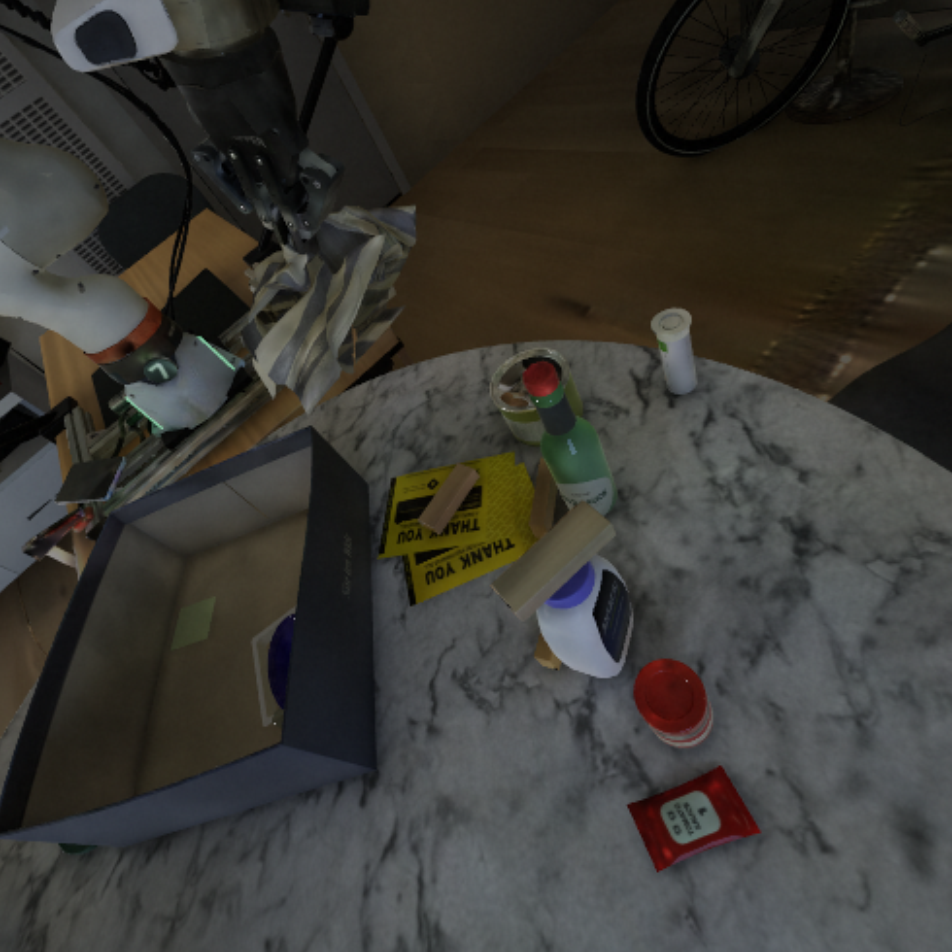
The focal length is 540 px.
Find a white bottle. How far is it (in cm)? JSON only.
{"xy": [587, 649], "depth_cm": 35.4}
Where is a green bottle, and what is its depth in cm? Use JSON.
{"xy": [564, 434], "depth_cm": 42.6}
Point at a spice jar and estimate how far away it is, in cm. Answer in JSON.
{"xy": [677, 725], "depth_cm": 33.5}
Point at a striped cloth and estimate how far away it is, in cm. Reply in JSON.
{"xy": [339, 300], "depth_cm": 46.9}
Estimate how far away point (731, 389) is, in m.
0.526
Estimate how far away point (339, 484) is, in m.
0.570
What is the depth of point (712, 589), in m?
0.425
